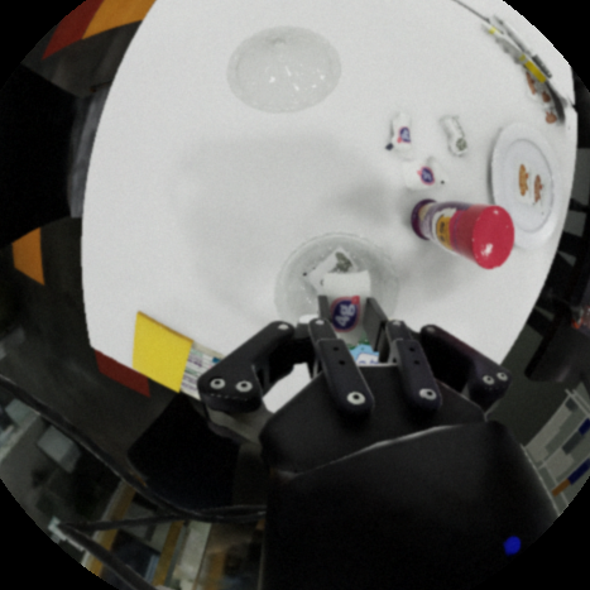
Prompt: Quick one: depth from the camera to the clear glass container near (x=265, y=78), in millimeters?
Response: about 173 mm

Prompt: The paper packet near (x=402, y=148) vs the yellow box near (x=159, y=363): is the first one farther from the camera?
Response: no

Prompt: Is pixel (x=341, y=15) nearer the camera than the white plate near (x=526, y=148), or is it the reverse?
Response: pixel (x=341, y=15)

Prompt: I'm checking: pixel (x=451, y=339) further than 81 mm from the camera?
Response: yes

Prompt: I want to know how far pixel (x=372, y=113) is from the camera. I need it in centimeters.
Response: about 20.2 cm

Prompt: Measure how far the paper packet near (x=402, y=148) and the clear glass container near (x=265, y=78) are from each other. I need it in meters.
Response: about 0.160 m

